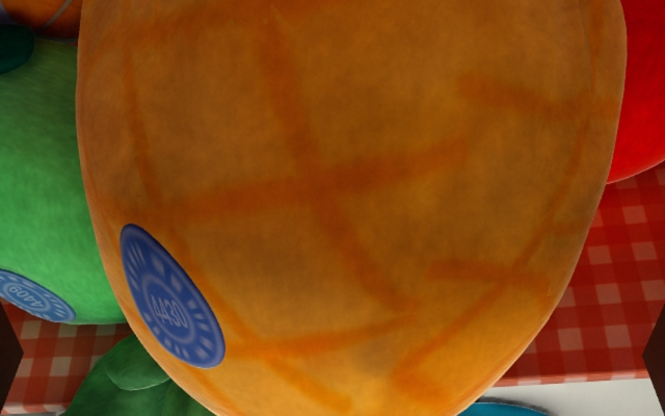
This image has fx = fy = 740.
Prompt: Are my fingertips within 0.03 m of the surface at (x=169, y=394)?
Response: no

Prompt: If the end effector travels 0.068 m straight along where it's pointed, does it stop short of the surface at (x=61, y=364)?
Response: no

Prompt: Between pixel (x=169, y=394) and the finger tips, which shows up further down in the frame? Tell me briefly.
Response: Pixel (x=169, y=394) is further down in the frame.

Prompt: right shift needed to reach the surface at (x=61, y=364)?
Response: no

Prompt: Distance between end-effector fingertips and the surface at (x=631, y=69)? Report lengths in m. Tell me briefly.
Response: 0.073 m from the fingertips.

